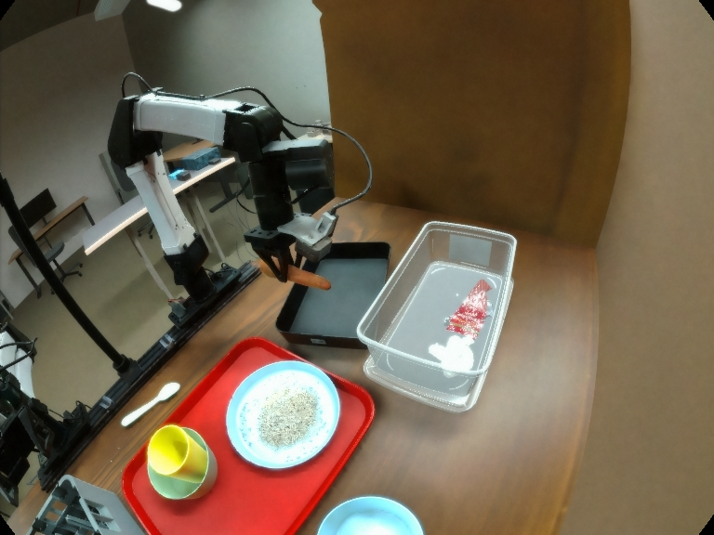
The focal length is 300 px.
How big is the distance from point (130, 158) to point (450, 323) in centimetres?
61.9

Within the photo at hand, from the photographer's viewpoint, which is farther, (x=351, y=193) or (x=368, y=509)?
(x=351, y=193)

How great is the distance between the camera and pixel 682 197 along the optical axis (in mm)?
185

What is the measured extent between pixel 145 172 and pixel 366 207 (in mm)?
635

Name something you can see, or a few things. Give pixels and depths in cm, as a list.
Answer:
- pale blue plate (242, 400): 44.0 cm
- grey dishwasher rack (118, 508): 25.7 cm
- orange carrot (316, 280): 47.7 cm
- clear plastic bin (424, 274): 60.7 cm
- yellow cup (163, 450): 31.7 cm
- clear lid (424, 396): 41.4 cm

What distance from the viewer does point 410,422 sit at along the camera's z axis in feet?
1.271

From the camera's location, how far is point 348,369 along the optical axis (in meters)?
0.478

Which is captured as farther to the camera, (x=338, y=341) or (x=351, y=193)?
(x=351, y=193)

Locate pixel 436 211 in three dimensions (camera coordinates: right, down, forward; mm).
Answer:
(225, -159, 815)

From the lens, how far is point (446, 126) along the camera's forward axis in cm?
65.2

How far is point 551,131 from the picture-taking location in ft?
1.679

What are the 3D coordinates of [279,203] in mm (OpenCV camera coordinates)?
(-114, -94, 424)

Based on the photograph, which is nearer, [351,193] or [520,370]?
[520,370]

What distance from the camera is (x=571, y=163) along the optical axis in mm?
523

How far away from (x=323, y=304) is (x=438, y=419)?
0.322 meters

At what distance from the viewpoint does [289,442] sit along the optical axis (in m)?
0.375

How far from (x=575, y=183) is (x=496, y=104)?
0.841 feet

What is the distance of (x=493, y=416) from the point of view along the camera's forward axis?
0.365 metres
